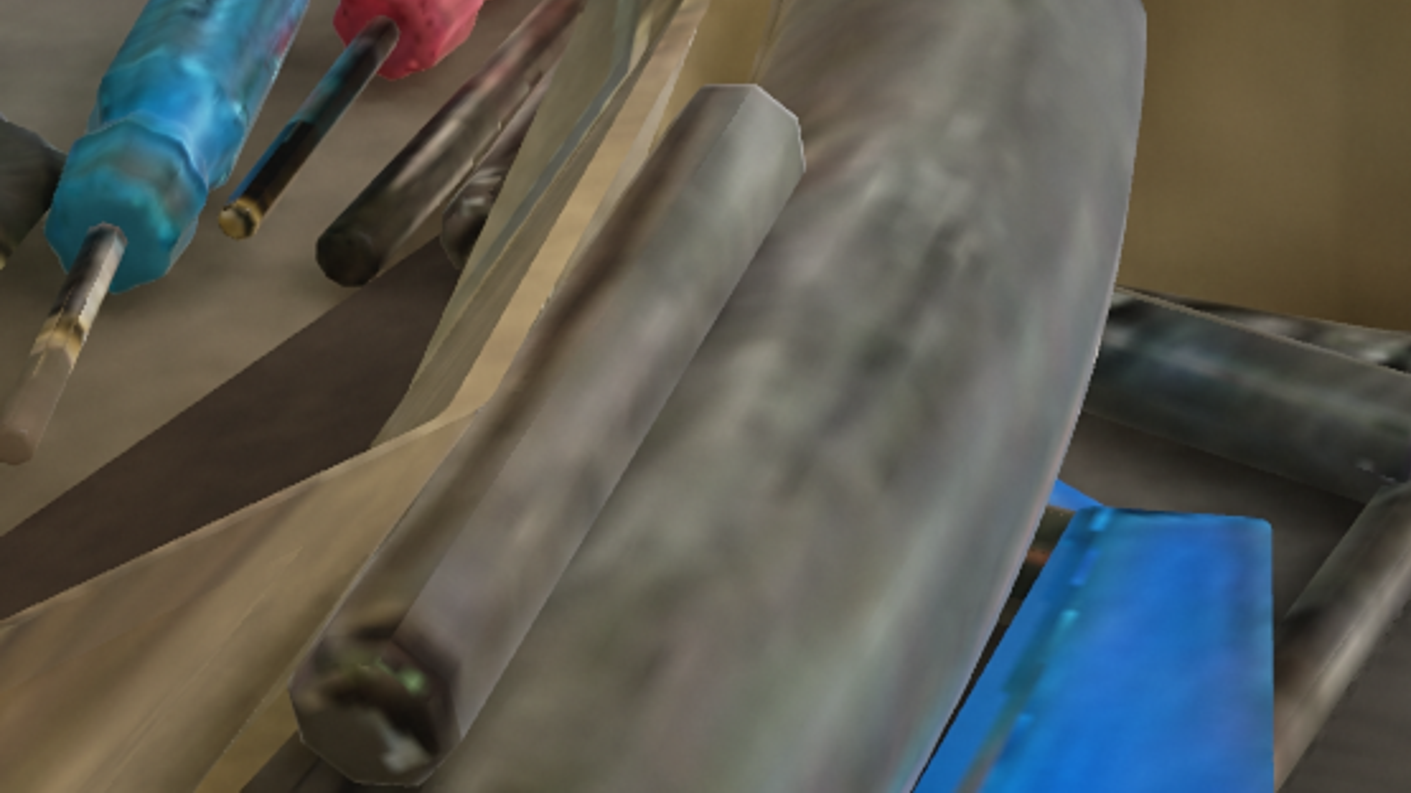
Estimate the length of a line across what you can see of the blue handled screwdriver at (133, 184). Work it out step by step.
True span ≈ 2.0 cm
Edges: (68, 153), (198, 215)
Apparent span = √((198 - 68)² + (215 - 153)²) = 144 px
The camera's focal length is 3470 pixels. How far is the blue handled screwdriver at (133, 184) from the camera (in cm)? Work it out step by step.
Depth = focal length · true span / apparent span = 3470 · 2.0 / 144 = 48.2 cm
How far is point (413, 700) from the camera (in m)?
0.26
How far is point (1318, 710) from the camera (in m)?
0.35
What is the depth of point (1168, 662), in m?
0.34
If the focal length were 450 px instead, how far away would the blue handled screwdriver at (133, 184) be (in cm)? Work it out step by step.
Depth = focal length · true span / apparent span = 450 · 2.0 / 144 = 6.2 cm
